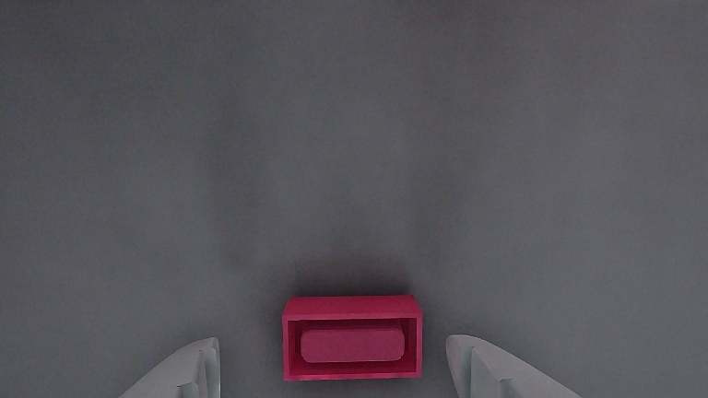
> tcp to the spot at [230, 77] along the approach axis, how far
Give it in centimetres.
1.5 cm along the approach axis.
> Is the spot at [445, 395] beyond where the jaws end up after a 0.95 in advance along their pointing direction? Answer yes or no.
No.
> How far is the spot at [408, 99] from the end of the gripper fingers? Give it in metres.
0.058 m in a straight line.
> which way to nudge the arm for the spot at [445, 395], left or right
For the spot at [445, 395], it's right.
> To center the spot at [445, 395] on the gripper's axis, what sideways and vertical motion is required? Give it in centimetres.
Go 2.1 cm right and 2.5 cm down.
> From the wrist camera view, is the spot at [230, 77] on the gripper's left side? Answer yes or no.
Yes.
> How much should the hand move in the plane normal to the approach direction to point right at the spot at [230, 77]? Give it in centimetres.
Aligning the claw with the spot at [230, 77] in the end effector's frame takes 3.4 cm left and 6.0 cm up.
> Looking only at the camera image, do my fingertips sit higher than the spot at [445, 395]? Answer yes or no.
Yes.
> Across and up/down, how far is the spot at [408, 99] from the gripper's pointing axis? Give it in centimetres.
The gripper should go 1.0 cm right and 5.5 cm up.
